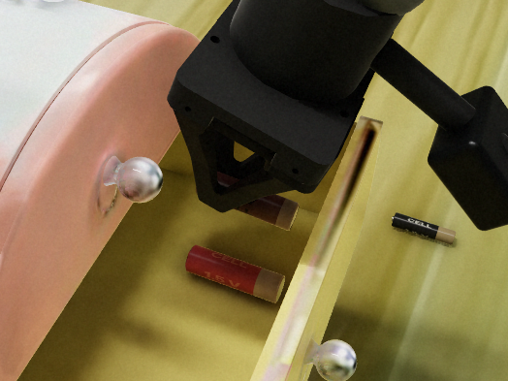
I'd like the real length of the red battery at (259, 284), please. Reply in plain English.
Around 5.1cm, longest side.

How wide must the gripper open to fit around the red battery at (259, 284)? Reply in plain English.
That'd be about 1.4cm.

At what distance from the camera does the red battery at (259, 284) appear? Reply in plain English.
Approximately 38.5cm.

